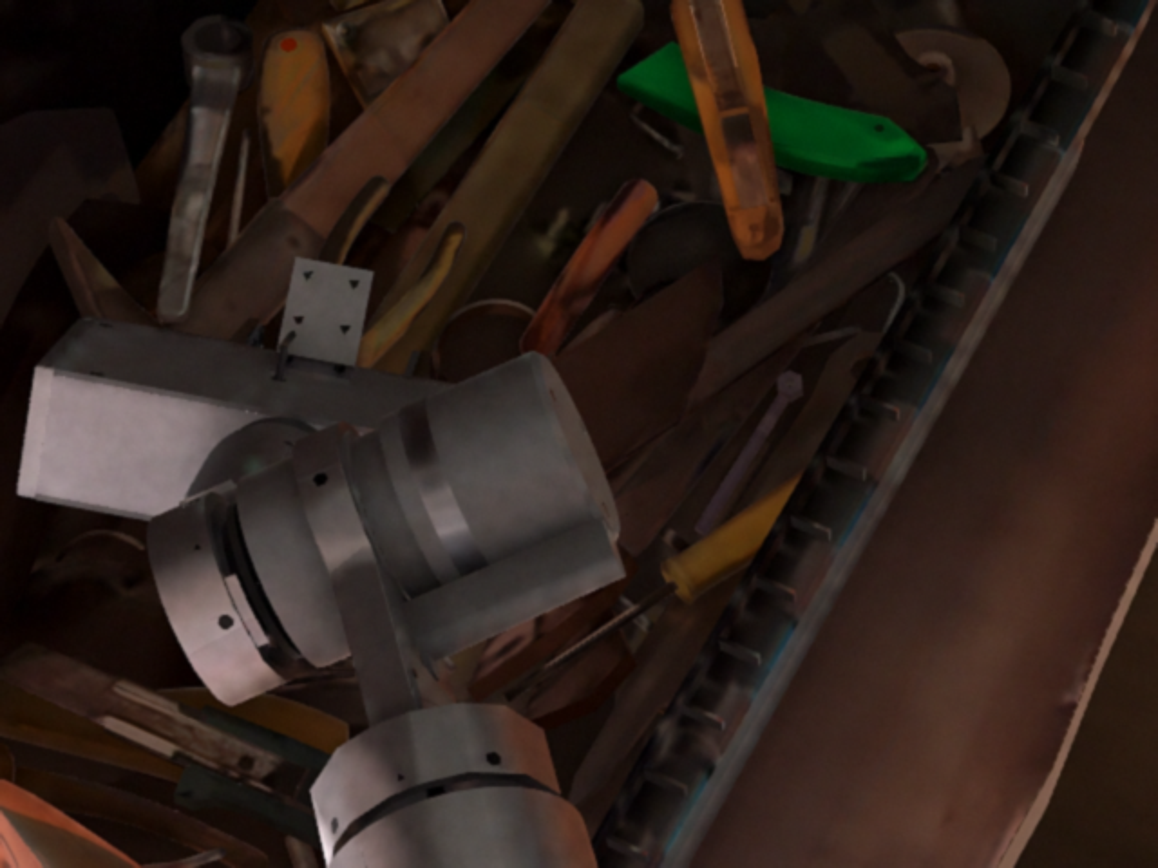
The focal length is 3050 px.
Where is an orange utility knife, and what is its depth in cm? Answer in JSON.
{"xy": [699, 37], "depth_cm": 124.5}
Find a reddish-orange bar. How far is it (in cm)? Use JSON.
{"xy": [561, 311], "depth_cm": 119.7}
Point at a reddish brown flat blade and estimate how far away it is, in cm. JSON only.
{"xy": [635, 364], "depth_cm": 116.1}
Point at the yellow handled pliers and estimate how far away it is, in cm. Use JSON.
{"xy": [420, 299], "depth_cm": 119.0}
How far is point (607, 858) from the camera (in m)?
0.957
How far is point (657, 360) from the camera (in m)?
1.158
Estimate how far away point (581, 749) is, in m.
1.120
